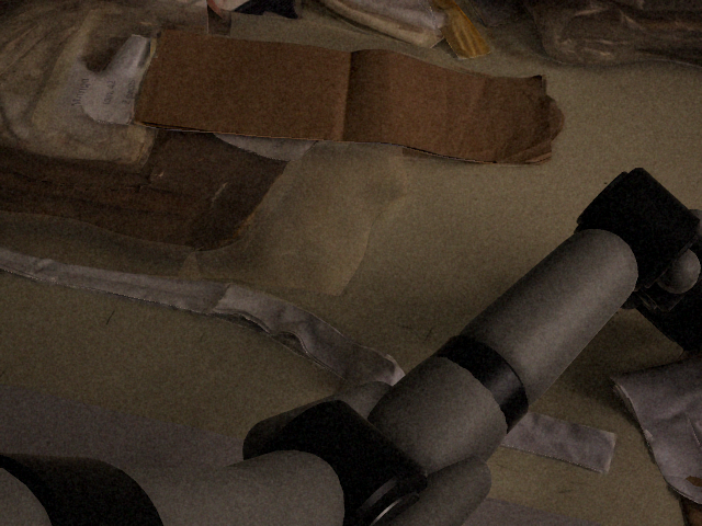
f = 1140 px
the narrow white fabric strip at 291,322 depth value - 102.9 centimeters
point 189,78 range from camera - 121.2 centimeters
real distance point 156,130 to the narrow white fabric strip at 291,322 - 28.9 centimeters
deeper object, point 546,313 vs point 116,115 - point 116,115
depth reading for point 574,39 - 125.3 centimeters
point 381,101 range from camera - 120.8 centimeters
